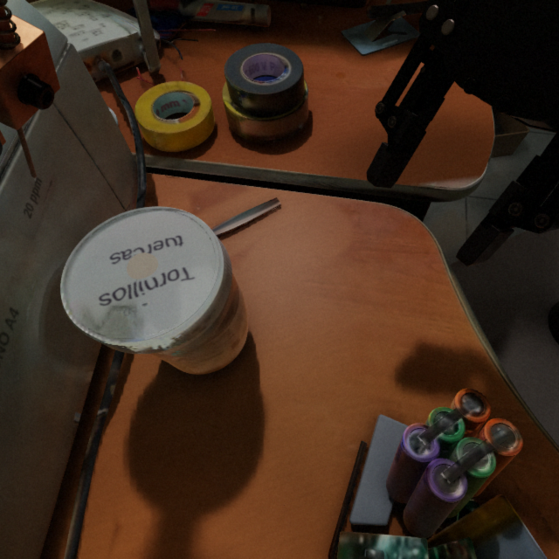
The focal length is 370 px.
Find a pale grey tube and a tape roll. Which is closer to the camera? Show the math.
Pale grey tube: at (229, 14), depth ≈ 40.1 cm
Tape roll: at (242, 124), depth ≈ 32.3 cm
Compare the depths: 32.3 < 40.1
Answer: tape roll
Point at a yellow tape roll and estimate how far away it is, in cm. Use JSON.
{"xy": [176, 95], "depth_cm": 33.6}
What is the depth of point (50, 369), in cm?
20.6
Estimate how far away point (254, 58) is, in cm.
32.2
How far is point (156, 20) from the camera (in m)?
0.400
